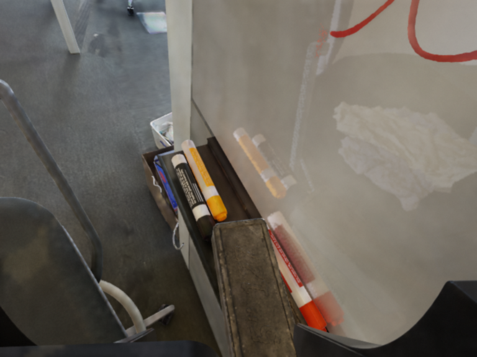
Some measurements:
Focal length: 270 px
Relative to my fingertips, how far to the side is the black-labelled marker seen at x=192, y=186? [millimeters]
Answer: Left 37 mm.
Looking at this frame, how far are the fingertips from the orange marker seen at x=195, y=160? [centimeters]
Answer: 22.0 cm.
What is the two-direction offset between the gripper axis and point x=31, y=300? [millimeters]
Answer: Left 258 mm, then down 145 mm.
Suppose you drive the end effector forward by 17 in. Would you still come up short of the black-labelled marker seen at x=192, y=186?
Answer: No.
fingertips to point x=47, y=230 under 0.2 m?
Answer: No.
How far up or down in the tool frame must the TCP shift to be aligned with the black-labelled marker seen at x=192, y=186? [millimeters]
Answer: Up 13 mm.
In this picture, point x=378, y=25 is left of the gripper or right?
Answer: Right.
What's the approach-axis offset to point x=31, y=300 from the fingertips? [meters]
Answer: 0.182 m.
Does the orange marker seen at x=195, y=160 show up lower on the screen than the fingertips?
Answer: No.
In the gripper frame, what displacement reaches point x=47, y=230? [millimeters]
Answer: Left 269 mm, then down 85 mm, then forward 260 mm.
